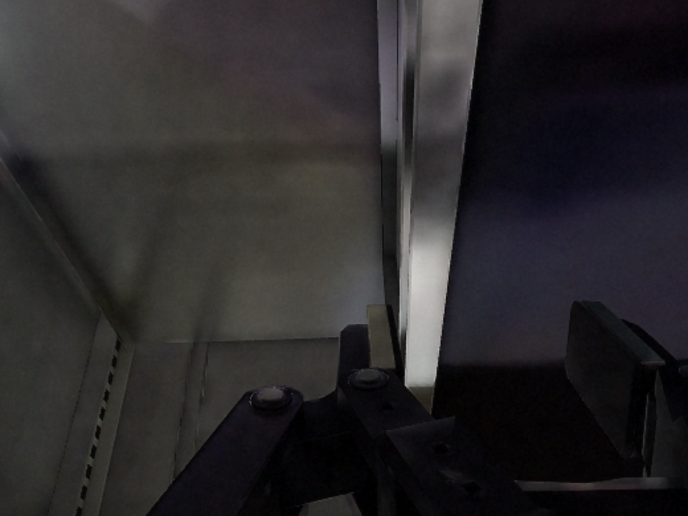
How far is the spot at <155, 511> from where the picture was taken (centimetres)? A rough figure will do. Leave out the unit.
Answer:
9
How far is the spot at <31, 474> from where the picture was taken (centimetres)? A rough figure will do. Leave out the unit.
Answer:
70
How far is the spot at <205, 21> from where the picture was taken (centimetres)? A rough figure will do. Leave out the unit.
Answer:
50
